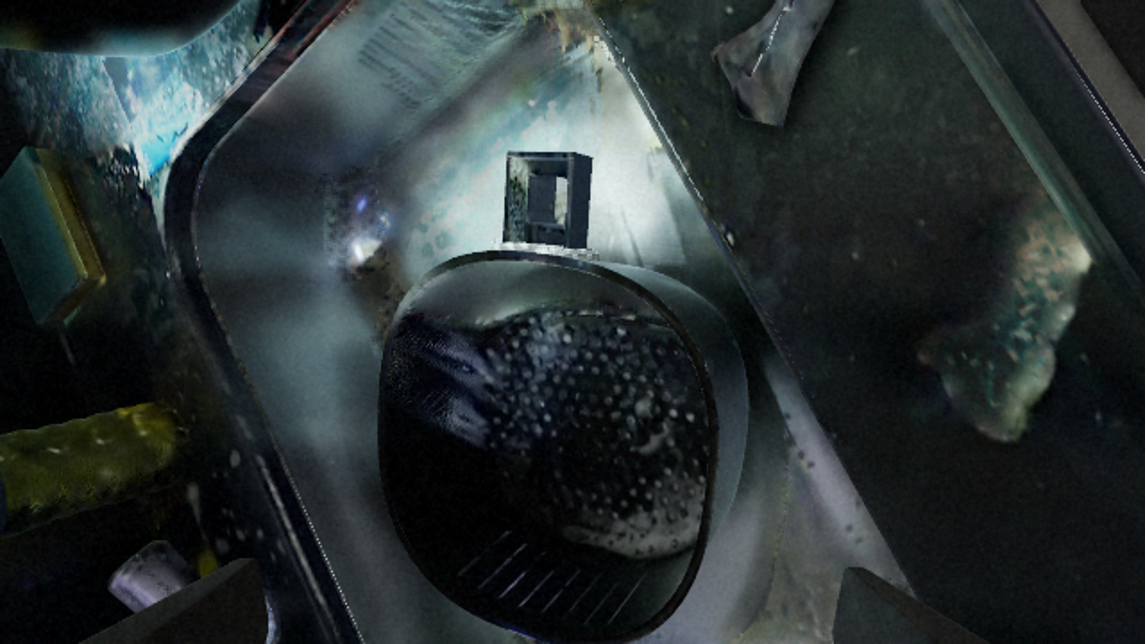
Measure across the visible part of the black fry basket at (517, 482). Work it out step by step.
Real size ≈ 21.9 cm
Edge pixels: (531, 638), (583, 259)
Apparent size = √((583 − 531)² + (638 − 259)²) = 383 px
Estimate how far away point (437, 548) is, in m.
0.456
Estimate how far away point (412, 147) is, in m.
0.532
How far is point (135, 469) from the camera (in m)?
0.431
